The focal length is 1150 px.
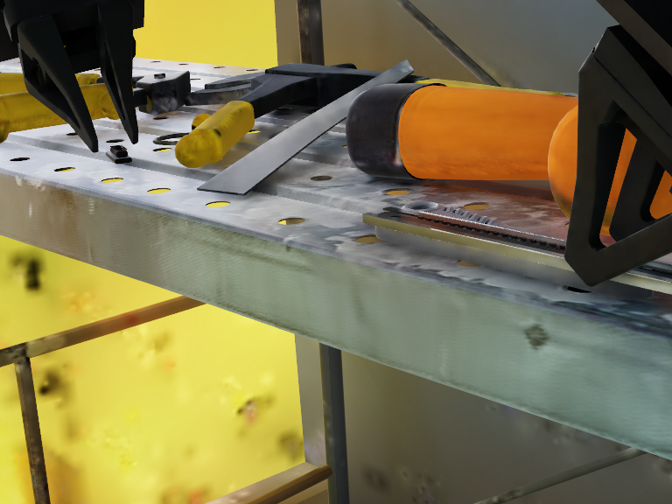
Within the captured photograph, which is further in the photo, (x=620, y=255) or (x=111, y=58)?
(x=111, y=58)

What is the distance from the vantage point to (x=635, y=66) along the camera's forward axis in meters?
0.331

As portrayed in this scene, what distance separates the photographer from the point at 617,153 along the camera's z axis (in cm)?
36.6

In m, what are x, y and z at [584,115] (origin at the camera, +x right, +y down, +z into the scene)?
(0.077, -0.042, 0.355)

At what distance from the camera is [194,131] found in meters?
0.635

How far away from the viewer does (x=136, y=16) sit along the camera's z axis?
0.735 m

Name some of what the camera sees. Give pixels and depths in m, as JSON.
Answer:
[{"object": "grey utility knife handle", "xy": [554, 270], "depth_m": 0.404}, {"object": "orange cordless drill", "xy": [495, 123], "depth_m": 0.526}, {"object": "grey flat metal strip", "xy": [276, 156], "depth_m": 0.614}, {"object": "black blade slider", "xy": [118, 153], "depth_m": 0.659}]

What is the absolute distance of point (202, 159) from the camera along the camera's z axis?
63.1 cm

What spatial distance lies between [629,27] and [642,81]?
24mm

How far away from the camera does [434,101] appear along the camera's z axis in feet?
1.800

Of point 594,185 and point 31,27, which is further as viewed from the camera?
point 31,27

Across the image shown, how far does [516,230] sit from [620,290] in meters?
0.063

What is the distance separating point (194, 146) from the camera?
0.626 meters

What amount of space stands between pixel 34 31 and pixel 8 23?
19mm

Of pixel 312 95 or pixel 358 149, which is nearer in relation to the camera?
pixel 358 149

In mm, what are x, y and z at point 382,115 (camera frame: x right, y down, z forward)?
(23, -67, 560)

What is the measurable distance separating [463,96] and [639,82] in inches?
8.52

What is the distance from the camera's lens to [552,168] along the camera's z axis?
45.5 cm
